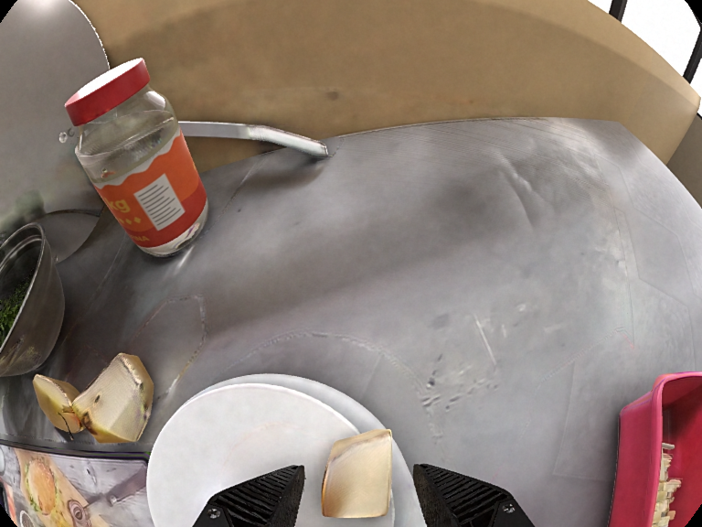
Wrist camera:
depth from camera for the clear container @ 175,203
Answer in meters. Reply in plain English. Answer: Seen from the camera, the clear container @ 175,203 lies at a depth of 0.219 meters.
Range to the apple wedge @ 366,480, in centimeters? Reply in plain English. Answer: From the lens, the apple wedge @ 366,480 is about 11.3 centimeters away.
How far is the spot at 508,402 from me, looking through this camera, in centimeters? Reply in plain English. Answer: Looking through the camera, the spot at 508,402 is about 18.1 centimeters away.
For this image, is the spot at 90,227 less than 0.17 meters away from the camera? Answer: no
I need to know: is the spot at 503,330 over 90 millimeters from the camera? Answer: yes
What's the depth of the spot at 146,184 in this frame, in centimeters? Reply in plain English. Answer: In camera coordinates, the spot at 146,184 has a depth of 18.6 centimeters.
